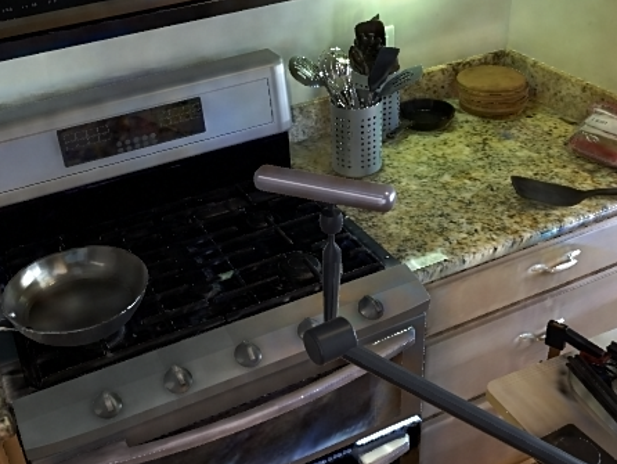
Q1. Next: point (500, 446) or the stove at (105, 359), which is closer to the camera?
A) the stove at (105, 359)
B) point (500, 446)
A1. A) the stove at (105, 359)

Q2. depth from camera for the steel frying pan at (83, 312)
A) 0.57 metres
B) 0.88 metres
C) 1.36 metres
D) 2.10 metres
A2. C) 1.36 metres

Q3. Point (609, 96) is how far from the camera?
A) 5.91 metres
B) 3.34 metres
C) 1.89 metres
A3. C) 1.89 metres

Q4. Estimate the real-world distance between the stove at (105, 359) and the steel frying pan at (83, 312).
A) 0.26 metres
B) 0.49 metres
C) 0.07 metres
D) 0.14 metres
A4. D) 0.14 metres

Q5. Range to point (184, 125)?
A) 1.63 metres
B) 0.76 metres
C) 3.54 metres
A5. A) 1.63 metres

Q6. What's the depth of point (39, 49) in this frame?
A) 1.19 metres
B) 0.17 metres
C) 0.62 metres
D) 0.32 metres
A6. A) 1.19 metres

Q7. Is point (435, 369) nearer the camera than point (67, 13), or is it the reverse?
A) point (67, 13)
B) point (435, 369)
A7. A) point (67, 13)

